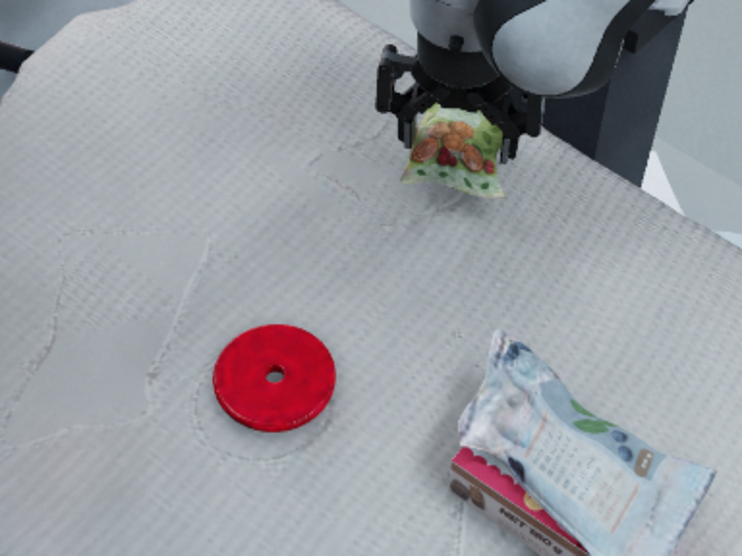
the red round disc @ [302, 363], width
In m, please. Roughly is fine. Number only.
0.10
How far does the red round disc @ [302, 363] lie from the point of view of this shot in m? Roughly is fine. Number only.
1.01
